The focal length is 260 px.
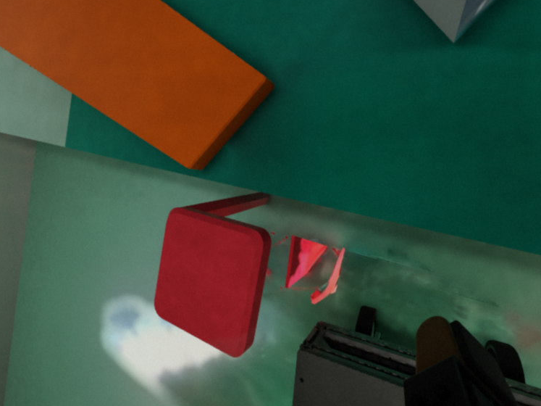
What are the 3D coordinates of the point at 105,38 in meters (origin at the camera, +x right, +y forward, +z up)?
(-0.148, 0.250, 0.151)

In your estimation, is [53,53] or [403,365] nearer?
[53,53]

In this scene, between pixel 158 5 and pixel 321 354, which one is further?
pixel 321 354

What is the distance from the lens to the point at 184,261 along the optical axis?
582 mm

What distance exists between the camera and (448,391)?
0.069 m

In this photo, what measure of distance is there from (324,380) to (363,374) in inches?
3.26

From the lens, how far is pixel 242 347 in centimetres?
51.6

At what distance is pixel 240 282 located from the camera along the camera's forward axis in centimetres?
50.3

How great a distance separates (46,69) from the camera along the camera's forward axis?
301 millimetres

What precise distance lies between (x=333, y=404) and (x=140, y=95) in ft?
1.981

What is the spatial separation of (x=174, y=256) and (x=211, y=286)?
11.7 centimetres

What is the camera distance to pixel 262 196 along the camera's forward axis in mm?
971

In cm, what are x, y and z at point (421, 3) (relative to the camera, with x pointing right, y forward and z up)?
(8.2, 12.5, 10.9)

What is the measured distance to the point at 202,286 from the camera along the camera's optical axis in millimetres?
555

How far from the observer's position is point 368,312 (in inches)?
29.06

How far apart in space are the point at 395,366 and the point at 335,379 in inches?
5.55

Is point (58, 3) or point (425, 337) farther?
point (58, 3)
